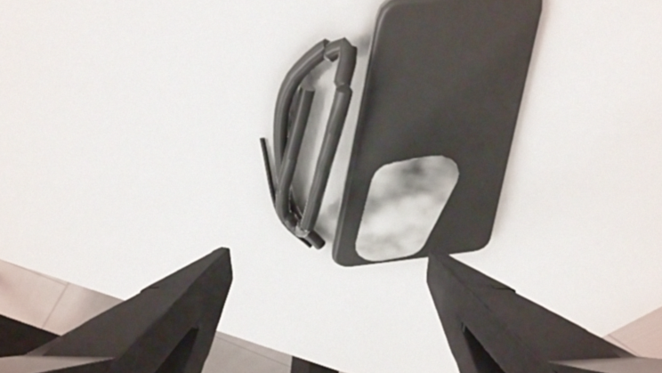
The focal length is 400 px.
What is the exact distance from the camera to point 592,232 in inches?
7.43

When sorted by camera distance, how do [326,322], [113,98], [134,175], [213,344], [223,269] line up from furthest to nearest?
[213,344] > [326,322] > [134,175] > [113,98] > [223,269]

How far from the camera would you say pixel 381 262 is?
0.630ft

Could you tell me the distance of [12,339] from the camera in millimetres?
359

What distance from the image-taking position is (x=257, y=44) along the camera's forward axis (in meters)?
0.138

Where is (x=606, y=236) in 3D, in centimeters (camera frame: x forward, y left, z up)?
(19.0, -13.1, -2.4)

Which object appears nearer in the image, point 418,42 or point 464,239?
point 418,42

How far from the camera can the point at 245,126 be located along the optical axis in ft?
0.519

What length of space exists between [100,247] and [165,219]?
0.042 metres

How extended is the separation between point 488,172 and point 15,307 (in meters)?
1.818

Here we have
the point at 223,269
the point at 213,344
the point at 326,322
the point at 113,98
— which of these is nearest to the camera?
the point at 223,269

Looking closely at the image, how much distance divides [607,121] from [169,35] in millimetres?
164

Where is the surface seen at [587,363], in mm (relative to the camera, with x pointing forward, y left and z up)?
(69, -44, -31)

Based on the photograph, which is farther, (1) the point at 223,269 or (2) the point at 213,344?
(2) the point at 213,344

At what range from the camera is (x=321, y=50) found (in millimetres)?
129

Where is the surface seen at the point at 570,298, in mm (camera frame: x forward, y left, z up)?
(219, -131, -61)

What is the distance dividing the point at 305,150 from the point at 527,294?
148 millimetres

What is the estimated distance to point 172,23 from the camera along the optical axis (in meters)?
0.135

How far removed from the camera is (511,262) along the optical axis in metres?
0.202

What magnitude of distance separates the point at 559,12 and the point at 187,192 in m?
0.158

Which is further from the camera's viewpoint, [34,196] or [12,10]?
[34,196]

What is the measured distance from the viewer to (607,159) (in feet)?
0.537

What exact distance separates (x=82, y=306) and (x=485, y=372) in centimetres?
167.4
